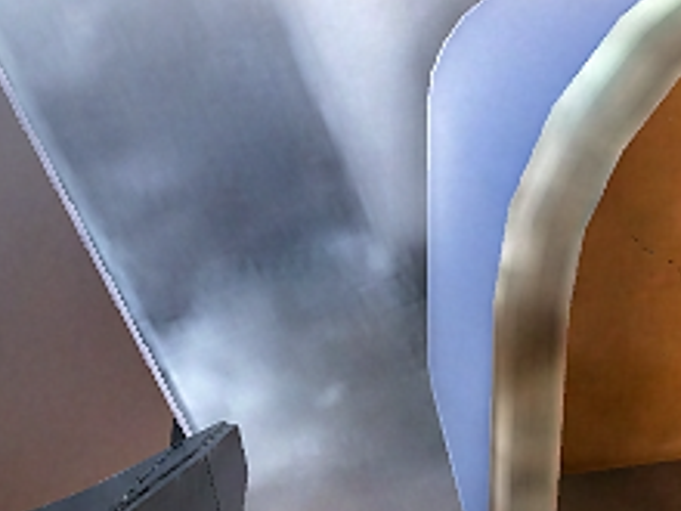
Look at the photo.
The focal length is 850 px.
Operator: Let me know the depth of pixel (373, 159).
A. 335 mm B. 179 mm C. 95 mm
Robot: B
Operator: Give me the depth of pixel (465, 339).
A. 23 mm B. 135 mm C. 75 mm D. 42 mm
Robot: B
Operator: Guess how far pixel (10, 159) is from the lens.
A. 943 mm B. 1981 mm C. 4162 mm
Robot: A
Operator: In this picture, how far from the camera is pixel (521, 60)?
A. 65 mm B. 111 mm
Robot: B
